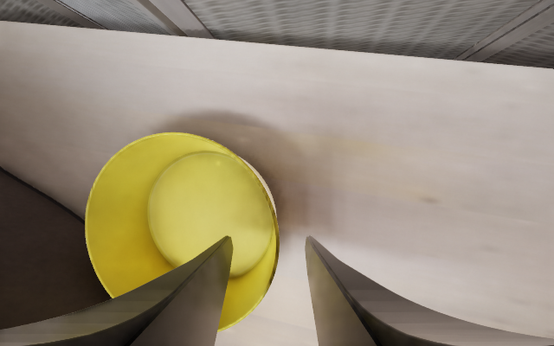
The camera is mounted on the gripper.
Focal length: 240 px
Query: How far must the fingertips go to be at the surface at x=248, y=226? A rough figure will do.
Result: ~5 cm.
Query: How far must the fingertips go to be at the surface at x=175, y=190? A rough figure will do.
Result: ~9 cm.
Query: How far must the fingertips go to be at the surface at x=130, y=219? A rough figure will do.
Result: ~11 cm.
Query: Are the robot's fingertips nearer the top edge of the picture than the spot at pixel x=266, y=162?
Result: No.
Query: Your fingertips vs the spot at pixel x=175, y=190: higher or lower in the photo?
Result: Lower.
